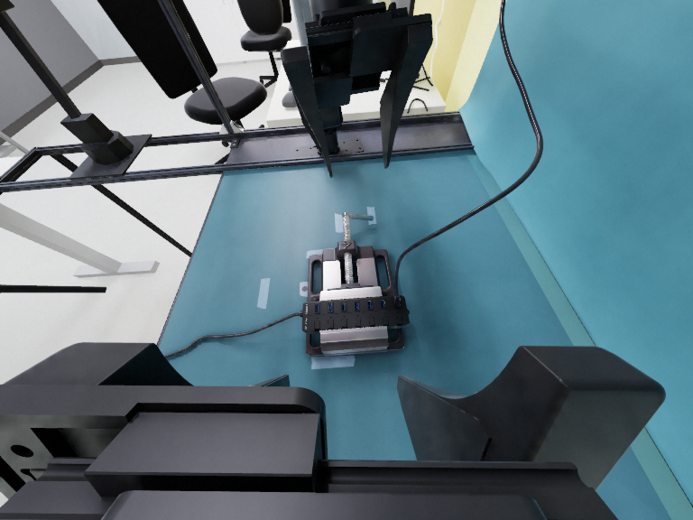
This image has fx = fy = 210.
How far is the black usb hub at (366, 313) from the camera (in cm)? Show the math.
Physical size ≈ 16.4 cm
Endpoints: (302, 318), (408, 311)
Apparent size = √((408 - 302)² + (318 - 311)²) = 106 px
Distance from the camera = focal length × physical size / apparent size = 210 × 16.4 / 106 = 32.5 cm
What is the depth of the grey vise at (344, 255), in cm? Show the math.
Physical size ≈ 16.3 cm
Endpoints: (308, 258), (387, 252)
Apparent size = √((387 - 308)² + (258 - 252)²) = 79 px
Distance from the camera = focal length × physical size / apparent size = 210 × 16.3 / 79 = 43.3 cm
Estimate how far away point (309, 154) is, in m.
0.61
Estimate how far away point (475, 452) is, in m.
0.06
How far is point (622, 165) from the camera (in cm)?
29.5
